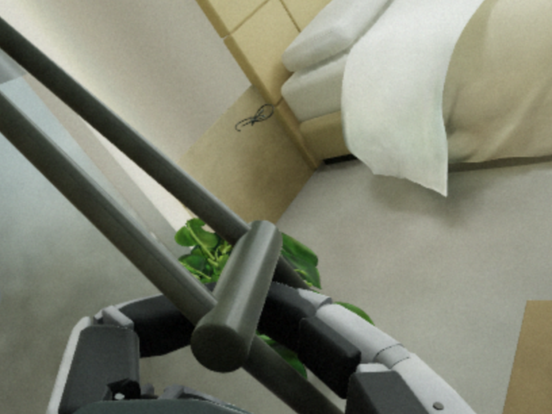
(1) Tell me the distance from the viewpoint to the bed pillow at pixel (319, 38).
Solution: About 202.2 cm.
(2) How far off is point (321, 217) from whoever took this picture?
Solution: The camera is 205.6 cm from point (321, 217).
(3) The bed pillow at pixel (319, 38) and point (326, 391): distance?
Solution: It comes to 138.7 cm.
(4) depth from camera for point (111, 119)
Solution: That's 17.0 cm.
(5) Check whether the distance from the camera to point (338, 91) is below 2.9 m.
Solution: yep
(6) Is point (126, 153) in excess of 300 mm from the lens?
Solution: nope
